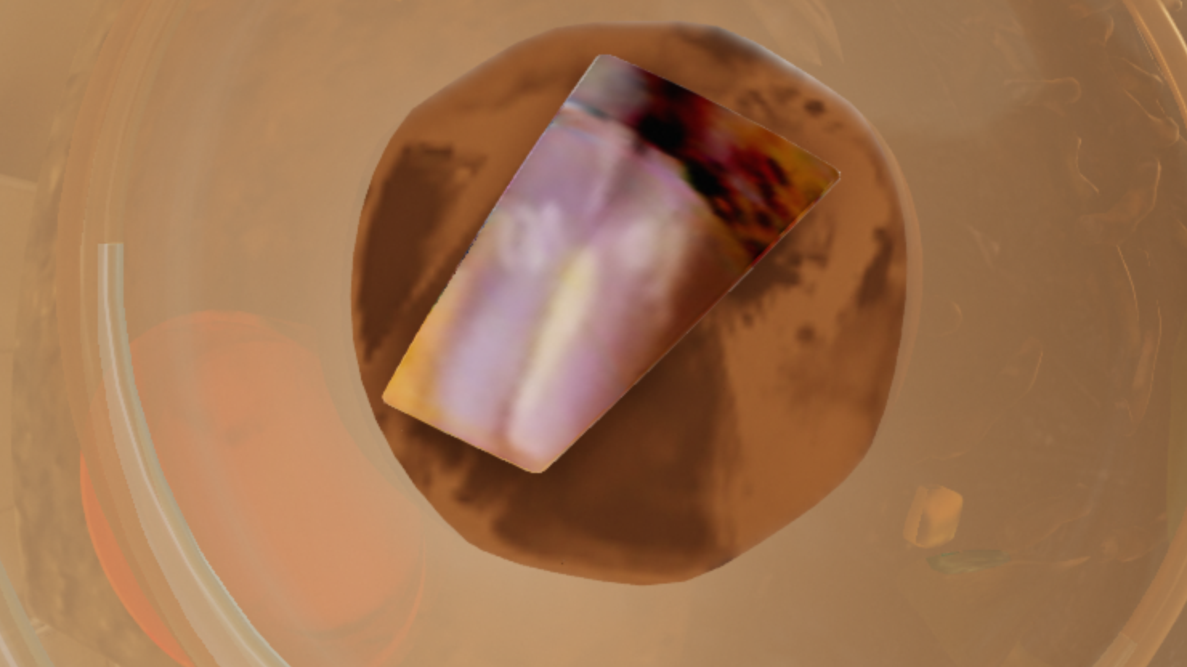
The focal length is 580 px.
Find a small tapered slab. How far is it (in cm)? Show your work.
Pixel: (488, 356)
Opposite edges: (494, 207), (684, 335)
Apparent size = sqrt((684 - 494)^2 + (335 - 207)^2) = 229 px
True size ≈ 2.6 cm
Depth = focal length * true size / apparent size = 580 * 2.6 / 229 = 6.6 cm
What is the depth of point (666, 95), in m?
0.061
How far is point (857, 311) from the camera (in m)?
0.071
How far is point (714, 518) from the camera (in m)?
0.071
